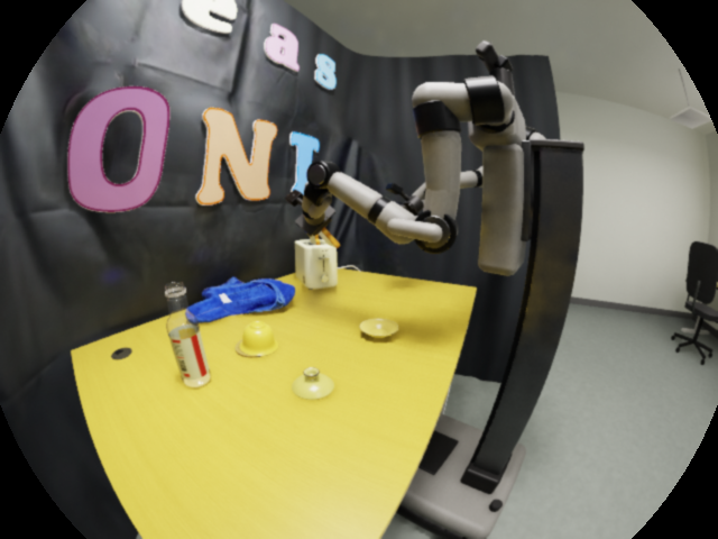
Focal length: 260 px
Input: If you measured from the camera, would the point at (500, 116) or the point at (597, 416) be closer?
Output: the point at (500, 116)
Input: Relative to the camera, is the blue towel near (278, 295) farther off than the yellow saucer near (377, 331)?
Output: yes
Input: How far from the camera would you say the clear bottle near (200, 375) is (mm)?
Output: 388 millimetres
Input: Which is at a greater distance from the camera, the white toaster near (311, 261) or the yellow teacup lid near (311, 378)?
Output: the white toaster
